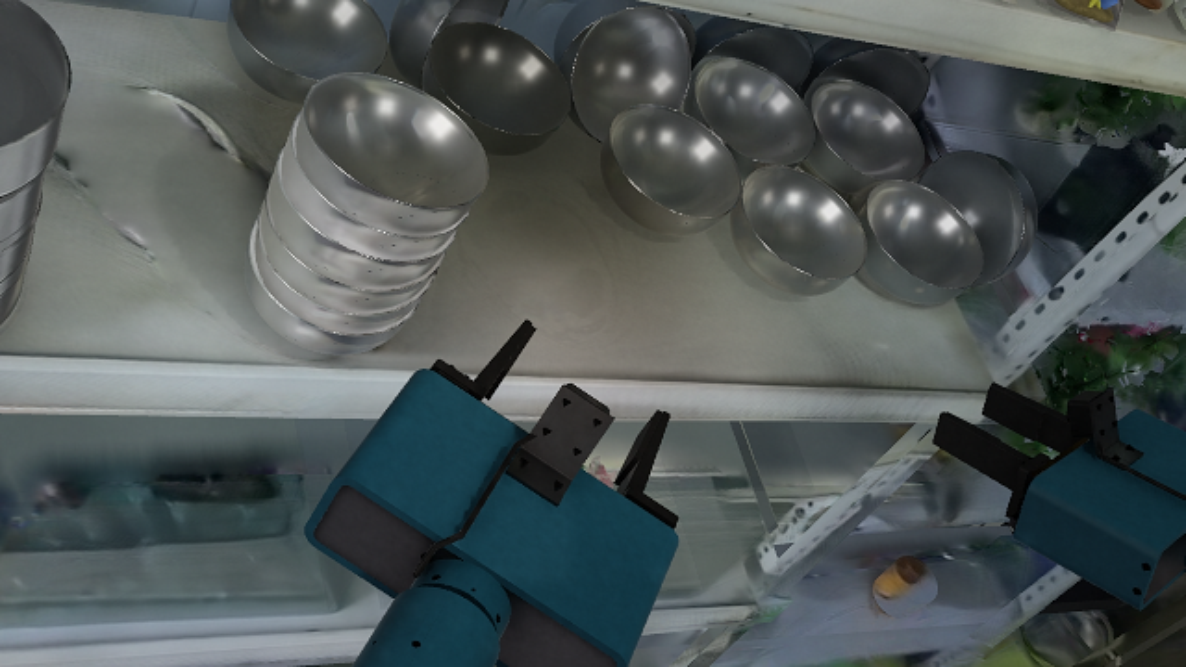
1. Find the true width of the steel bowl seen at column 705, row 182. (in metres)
0.12 m
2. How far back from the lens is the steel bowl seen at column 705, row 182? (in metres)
1.20 m
